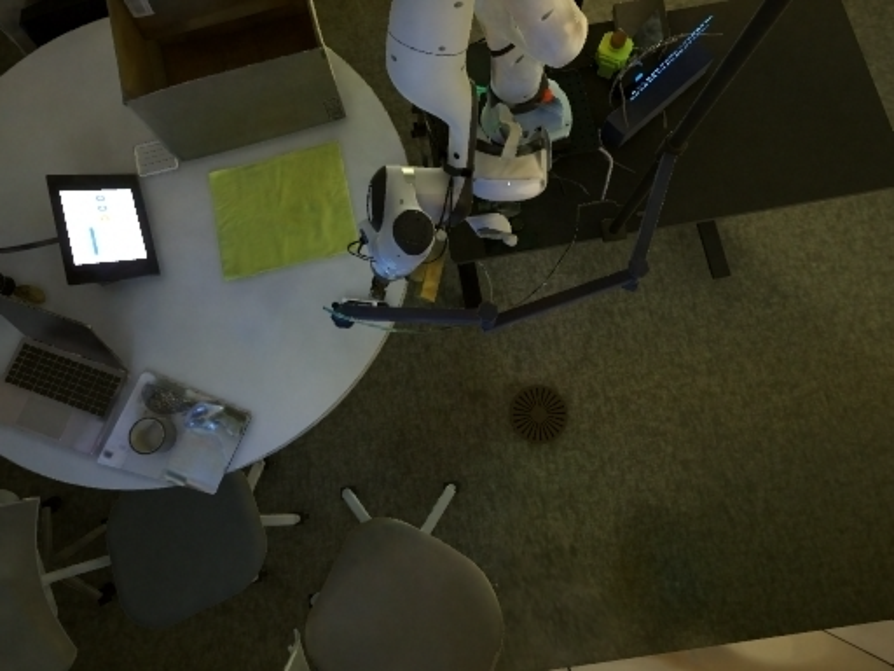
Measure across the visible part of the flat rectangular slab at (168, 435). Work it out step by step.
Physical span ≈ 29.7 cm
Edges: (120, 416), (230, 461)
Span in the image = sqrt((230 - 120)^2 + (461 - 416)^2) = 119 px
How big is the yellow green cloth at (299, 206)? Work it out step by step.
Physical span ≈ 35.6 cm
Edges: (216, 225), (349, 195)
Span in the image = sqrt((349 - 216)^2 + (225 - 195)^2) = 136 px
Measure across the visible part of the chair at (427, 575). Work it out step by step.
Physical span ≈ 43.0 cm
Edges: (328, 575), (484, 575)
Span in the image = 484 - 328 = 156 px
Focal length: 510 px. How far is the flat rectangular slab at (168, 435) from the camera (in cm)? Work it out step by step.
Depth = focal length * physical span / span in the image = 510 * 29.7 / 119 = 127.3 cm
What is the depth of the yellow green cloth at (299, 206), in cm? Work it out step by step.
Depth = focal length * physical span / span in the image = 510 * 35.6 / 136 = 133.5 cm
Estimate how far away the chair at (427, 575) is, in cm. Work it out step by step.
Depth = focal length * physical span / span in the image = 510 * 43.0 / 156 = 140.6 cm
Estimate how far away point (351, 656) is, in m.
1.37
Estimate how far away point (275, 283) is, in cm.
131.8
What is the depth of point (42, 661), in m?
1.23
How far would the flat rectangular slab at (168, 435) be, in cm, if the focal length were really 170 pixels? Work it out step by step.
Depth = focal length * physical span / span in the image = 170 * 29.7 / 119 = 42.4 cm
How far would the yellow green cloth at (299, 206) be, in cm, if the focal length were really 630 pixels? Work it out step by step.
Depth = focal length * physical span / span in the image = 630 * 35.6 / 136 = 164.9 cm
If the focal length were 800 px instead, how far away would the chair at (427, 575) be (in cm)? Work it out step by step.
Depth = focal length * physical span / span in the image = 800 * 43.0 / 156 = 220.5 cm
